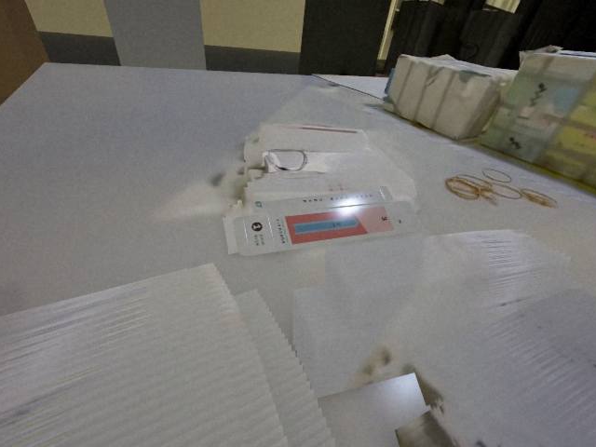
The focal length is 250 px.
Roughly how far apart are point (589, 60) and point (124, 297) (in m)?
0.819

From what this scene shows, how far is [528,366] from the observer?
0.156m

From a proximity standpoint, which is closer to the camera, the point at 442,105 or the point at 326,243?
the point at 326,243

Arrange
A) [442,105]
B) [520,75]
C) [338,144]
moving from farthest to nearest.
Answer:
[442,105] > [520,75] > [338,144]

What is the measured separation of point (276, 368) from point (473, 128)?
804mm

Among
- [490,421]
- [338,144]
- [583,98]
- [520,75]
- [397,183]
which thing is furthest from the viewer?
[520,75]

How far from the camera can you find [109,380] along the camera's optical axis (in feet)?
0.341

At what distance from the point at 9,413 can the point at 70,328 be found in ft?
0.110

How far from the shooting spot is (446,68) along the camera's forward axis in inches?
26.65

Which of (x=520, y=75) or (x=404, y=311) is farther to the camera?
(x=520, y=75)

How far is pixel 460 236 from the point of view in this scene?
0.213 m

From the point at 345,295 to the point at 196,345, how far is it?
0.093m

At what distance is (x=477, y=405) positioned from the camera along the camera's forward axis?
0.449ft

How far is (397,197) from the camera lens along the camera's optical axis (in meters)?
0.352

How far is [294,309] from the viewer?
18.4 centimetres

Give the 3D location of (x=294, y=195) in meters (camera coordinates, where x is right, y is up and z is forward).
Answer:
(-0.004, 0.035, 0.308)

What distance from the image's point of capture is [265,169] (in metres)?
0.357

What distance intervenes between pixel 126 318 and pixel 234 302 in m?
0.053

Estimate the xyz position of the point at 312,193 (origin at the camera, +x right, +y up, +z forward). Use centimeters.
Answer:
(1.8, 3.8, 31.7)

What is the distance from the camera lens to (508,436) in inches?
5.09

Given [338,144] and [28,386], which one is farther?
[338,144]

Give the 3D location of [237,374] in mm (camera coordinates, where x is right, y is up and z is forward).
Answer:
(-27, -67, 112)

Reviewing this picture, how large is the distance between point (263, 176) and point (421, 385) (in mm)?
256
